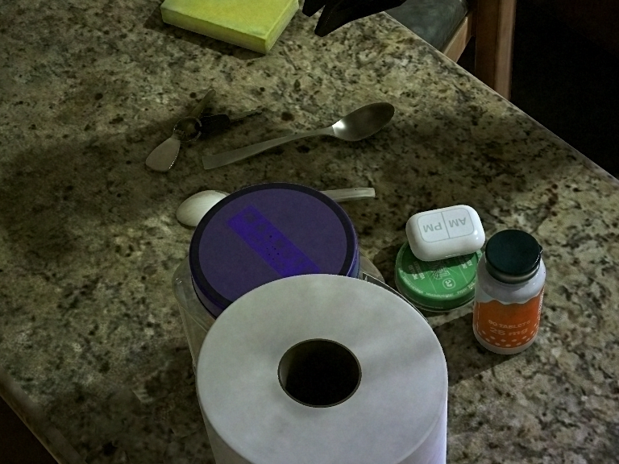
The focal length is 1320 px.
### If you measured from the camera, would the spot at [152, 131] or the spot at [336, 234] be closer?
The spot at [336, 234] is nearer the lens.

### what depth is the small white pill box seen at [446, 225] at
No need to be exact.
It's about 1.05 m away.

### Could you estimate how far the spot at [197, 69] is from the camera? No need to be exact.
It's 1.22 m away.

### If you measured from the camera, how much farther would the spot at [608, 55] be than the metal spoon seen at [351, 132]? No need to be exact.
The gap is 1.34 m.

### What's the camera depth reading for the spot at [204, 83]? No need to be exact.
I'd estimate 1.21 m.

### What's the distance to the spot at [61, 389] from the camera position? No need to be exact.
1.03 m from the camera.

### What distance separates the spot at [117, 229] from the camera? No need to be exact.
Roughly 1.12 m.

